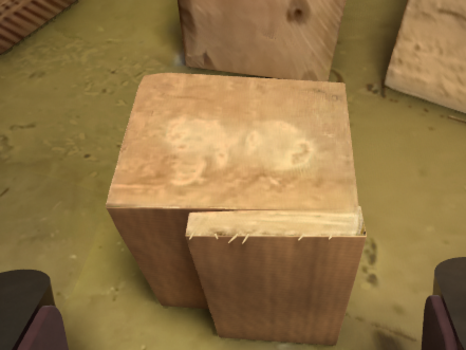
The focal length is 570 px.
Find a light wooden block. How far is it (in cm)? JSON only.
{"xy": [252, 226], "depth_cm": 16.0}
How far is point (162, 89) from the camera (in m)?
0.196
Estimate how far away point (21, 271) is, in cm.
15.3
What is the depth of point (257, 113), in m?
0.189
